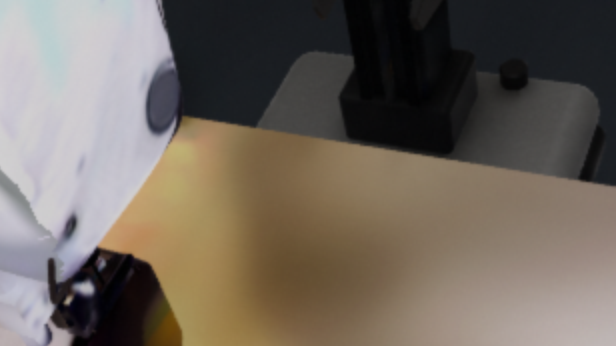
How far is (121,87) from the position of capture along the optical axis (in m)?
0.251

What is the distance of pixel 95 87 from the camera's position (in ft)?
0.782

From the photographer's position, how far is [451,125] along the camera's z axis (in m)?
1.378

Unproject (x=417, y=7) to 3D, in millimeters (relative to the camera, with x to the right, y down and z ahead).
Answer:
(52, -80, 501)

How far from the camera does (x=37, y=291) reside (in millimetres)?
290

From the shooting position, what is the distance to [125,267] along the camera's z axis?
0.341 metres

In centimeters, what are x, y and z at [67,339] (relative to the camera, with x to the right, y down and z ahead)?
(-8.2, 5.6, 33.4)

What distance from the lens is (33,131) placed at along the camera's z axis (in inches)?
8.49

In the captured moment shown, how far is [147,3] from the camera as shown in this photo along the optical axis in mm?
254

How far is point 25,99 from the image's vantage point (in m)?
0.210

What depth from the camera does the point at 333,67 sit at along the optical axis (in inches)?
62.40
